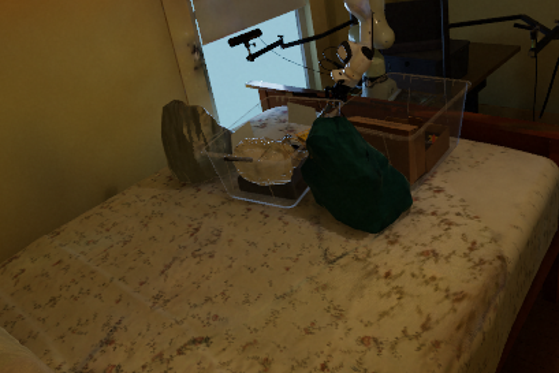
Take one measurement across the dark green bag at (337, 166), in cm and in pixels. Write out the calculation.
Real span ≈ 40.4 cm
Opposite edges: (307, 136), (393, 222)
Span in the image = √((393 − 307)² + (222 − 136)²) = 122 px
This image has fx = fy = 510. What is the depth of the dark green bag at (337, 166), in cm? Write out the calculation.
Distance from the camera = focal length × real span / span in the image = 510 × 40.4 / 122 = 168.9 cm
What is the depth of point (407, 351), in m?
1.25
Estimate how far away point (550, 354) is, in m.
2.04
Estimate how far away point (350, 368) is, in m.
1.24
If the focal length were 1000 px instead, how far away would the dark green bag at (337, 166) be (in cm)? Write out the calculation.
Distance from the camera = focal length × real span / span in the image = 1000 × 40.4 / 122 = 331.1 cm
